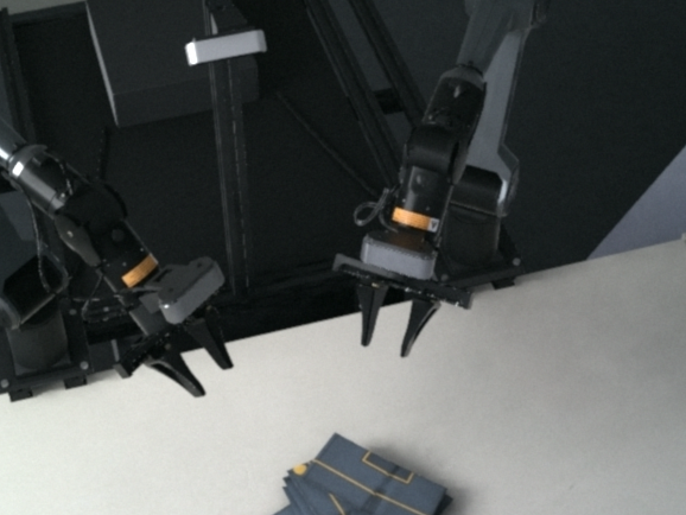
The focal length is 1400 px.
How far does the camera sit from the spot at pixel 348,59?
From the viewpoint of this photo, the spot at pixel 348,59 is 2.26 metres away.
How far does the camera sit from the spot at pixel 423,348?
From the viewpoint of this photo, the spot at pixel 423,348 is 1.87 metres away.
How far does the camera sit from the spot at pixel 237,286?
From the viewpoint of this photo, the spot at pixel 237,286 is 1.93 metres away.
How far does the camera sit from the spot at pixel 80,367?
From the viewpoint of this photo, the spot at pixel 80,367 is 1.81 metres away.
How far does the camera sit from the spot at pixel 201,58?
From the viewpoint of this photo, the spot at pixel 201,58 is 1.56 metres away.
